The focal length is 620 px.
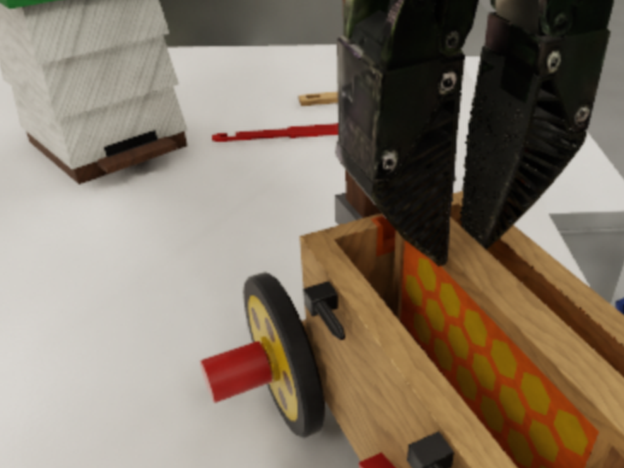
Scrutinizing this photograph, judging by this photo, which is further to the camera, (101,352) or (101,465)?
(101,352)

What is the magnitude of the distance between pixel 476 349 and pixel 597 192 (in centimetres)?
100.8

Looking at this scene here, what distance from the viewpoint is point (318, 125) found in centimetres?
57.8

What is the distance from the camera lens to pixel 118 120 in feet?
1.67

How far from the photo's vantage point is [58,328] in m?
0.38

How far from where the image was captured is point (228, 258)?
1.394ft

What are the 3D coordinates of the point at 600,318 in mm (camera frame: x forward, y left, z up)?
(196, -96, -28)

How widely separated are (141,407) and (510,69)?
0.25m

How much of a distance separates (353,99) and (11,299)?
31.1 centimetres

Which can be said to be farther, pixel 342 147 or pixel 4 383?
pixel 4 383

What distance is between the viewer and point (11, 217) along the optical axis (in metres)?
0.48

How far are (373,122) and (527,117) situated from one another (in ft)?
0.16

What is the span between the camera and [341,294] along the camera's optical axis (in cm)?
21.4

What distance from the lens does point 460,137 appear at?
558mm

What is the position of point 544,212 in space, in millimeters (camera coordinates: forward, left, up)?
(454, -176, 16)

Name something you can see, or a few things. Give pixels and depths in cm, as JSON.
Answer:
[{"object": "wheel", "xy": [284, 388], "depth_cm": 28.5}, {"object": "hive", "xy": [84, 93], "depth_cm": 48.3}]

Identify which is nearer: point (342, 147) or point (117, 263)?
point (342, 147)

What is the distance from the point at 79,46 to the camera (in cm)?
46.6
